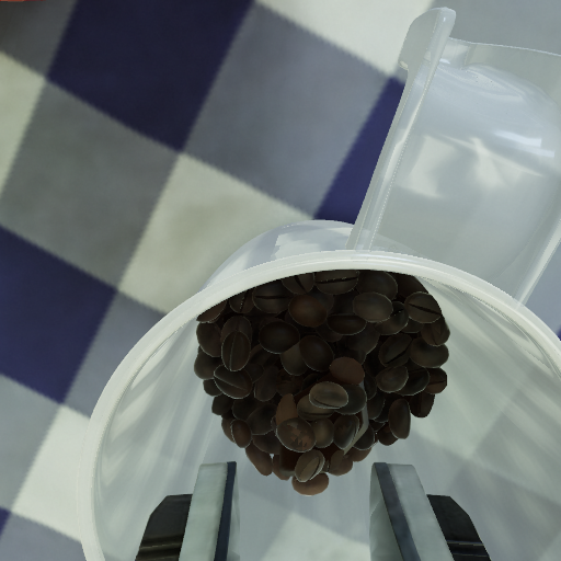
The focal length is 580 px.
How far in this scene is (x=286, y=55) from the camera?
15.3 cm

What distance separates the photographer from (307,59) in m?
0.154

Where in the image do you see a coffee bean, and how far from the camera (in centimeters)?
[240,388], 13.8 centimeters

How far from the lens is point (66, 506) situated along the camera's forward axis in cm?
19.0

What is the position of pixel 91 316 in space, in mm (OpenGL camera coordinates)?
(-56, -11, -173)

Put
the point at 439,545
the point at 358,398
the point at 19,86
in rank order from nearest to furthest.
the point at 439,545, the point at 358,398, the point at 19,86

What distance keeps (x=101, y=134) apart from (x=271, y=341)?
0.245 ft

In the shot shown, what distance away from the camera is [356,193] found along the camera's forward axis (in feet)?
0.534

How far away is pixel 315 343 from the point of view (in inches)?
5.40

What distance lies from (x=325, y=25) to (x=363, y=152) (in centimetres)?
3.4

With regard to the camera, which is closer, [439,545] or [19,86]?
[439,545]

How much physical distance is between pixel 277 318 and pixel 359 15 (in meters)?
0.081

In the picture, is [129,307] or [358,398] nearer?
[358,398]

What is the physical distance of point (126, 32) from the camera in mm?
152

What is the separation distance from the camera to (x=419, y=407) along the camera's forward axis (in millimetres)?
153

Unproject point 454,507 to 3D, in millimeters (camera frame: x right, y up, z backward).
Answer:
(28, -36, -93)

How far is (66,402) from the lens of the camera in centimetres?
18.0
